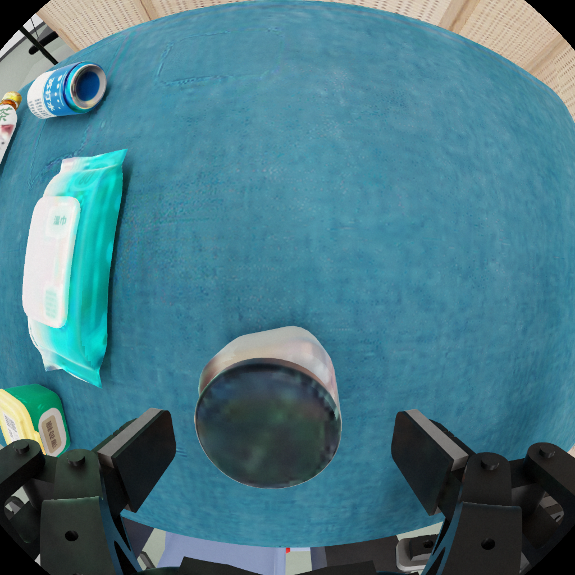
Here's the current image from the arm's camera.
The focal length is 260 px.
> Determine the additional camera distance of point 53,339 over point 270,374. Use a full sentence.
The distance from the camera to point 53,339 minus the distance to point 270,374 comes out to 5.3 centimeters.
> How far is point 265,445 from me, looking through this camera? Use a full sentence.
Judging by eye, point 265,445 is 9.6 centimeters from the camera.
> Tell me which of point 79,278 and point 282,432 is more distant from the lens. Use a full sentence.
As for point 79,278 and point 282,432, the farther away is point 79,278.
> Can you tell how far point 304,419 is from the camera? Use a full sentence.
Seen from the camera, point 304,419 lies at a depth of 9.6 centimeters.
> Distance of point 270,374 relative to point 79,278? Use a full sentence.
Measured in 3D, the distance from point 79,278 to point 270,374 is 16.6 centimeters.
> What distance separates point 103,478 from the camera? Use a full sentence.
The camera is separated from point 103,478 by 3.9 centimeters.
